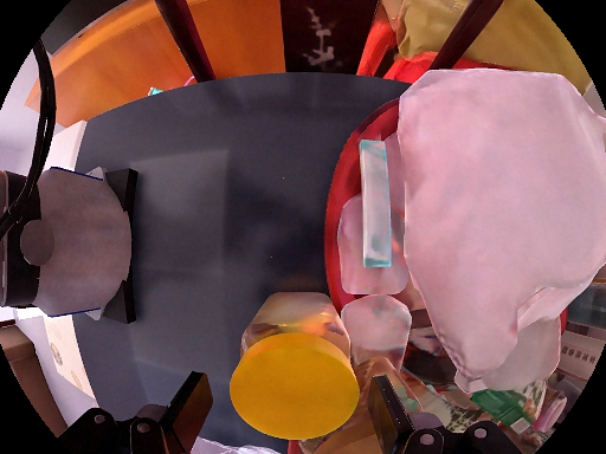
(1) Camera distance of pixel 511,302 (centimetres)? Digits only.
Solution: 7.0
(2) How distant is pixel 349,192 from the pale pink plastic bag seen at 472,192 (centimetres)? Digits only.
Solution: 10.3
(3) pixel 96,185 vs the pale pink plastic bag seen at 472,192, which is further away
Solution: pixel 96,185
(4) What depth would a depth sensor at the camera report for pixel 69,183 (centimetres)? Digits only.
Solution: 12.5
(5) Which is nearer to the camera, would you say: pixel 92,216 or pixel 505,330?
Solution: pixel 505,330
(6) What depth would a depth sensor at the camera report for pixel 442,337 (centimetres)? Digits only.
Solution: 10.4
